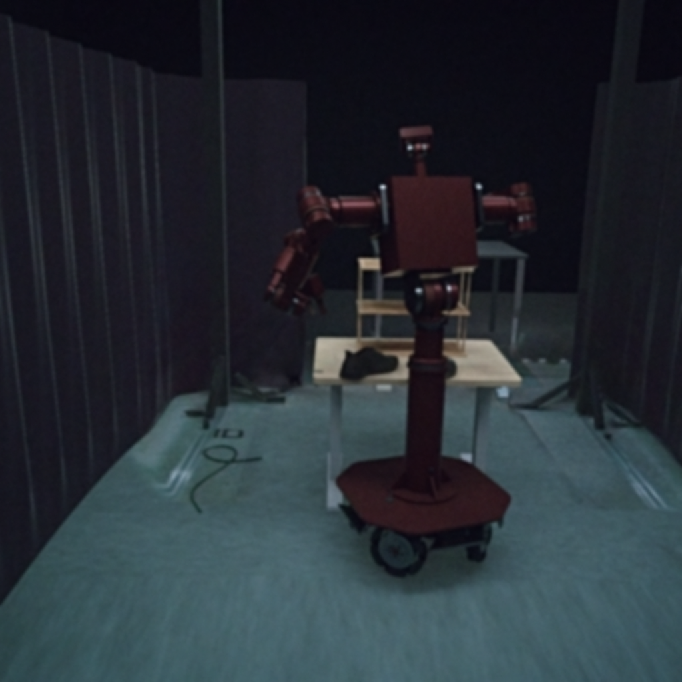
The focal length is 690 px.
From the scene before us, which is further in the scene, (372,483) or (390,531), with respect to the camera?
(372,483)

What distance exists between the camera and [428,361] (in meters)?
2.326

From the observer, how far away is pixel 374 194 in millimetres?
2230

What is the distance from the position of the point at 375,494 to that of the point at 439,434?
313 millimetres

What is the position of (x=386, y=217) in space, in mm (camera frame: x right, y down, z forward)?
(145, -393, 2202)

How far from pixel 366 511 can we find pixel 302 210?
1.018 meters

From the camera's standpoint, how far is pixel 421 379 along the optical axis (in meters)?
2.335

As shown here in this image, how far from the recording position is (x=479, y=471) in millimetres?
2640

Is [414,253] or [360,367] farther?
[360,367]

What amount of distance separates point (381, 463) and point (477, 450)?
523 mm

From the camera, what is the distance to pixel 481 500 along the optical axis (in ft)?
7.937

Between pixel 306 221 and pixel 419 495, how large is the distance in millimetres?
1027

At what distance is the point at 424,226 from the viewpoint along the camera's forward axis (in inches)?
88.07

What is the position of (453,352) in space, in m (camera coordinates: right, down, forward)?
(0.483, 0.050, 2.985)

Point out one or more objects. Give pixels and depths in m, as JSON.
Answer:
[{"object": "black sneaker", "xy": [376, 365], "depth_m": 2.672}]

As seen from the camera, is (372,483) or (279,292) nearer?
(279,292)

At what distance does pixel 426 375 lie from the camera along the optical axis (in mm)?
2327

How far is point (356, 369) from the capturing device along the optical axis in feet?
8.554
